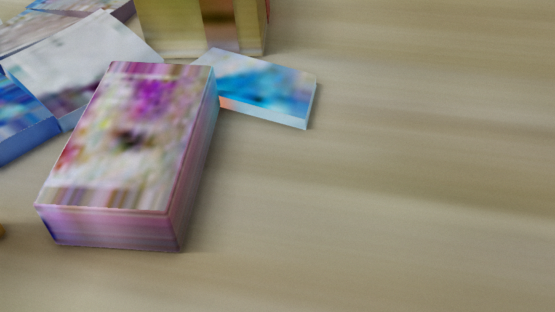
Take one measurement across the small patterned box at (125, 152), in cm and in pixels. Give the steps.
True size ≈ 12.4 cm
Edges: (70, 137), (201, 173)
Size in the image = sqrt((201 - 70)^2 + (173 - 137)^2) = 136 px
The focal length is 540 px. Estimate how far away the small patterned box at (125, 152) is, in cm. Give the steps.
Depth = focal length * true size / size in the image = 540 * 12.4 / 136 = 49.2 cm
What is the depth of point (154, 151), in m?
0.484
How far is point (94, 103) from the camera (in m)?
0.537
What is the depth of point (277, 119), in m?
0.588
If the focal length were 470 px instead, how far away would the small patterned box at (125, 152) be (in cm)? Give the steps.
Depth = focal length * true size / size in the image = 470 * 12.4 / 136 = 42.9 cm
